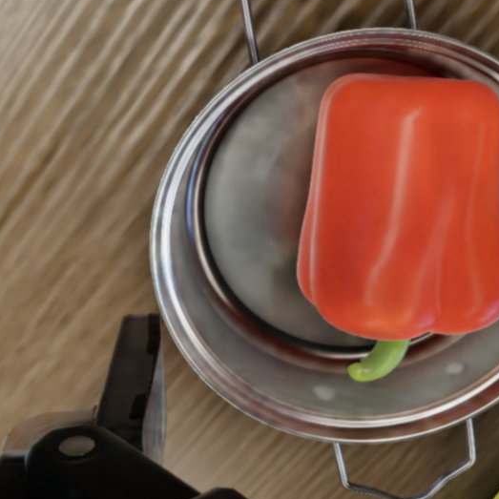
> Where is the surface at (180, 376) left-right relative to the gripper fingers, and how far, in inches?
Taken left-right from the claw, the surface at (180, 376) is located 1.8 inches left.
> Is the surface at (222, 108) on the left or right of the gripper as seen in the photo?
For alignment with the surface at (222, 108), the direction of travel is left.
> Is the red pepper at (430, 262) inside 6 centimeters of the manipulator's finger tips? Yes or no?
Yes.
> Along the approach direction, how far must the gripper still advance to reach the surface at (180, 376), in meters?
The along-axis distance from the fingertips to the surface at (180, 376) works out to 0.072 meters.
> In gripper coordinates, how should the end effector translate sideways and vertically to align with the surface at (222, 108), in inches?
To center the surface at (222, 108) on the tool axis, the gripper moves 1.3 inches left and 1.2 inches up.
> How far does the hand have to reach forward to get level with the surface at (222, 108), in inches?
Only counting the approach direction, the surface at (222, 108) is forward of the fingertip plane by 1.7 inches.
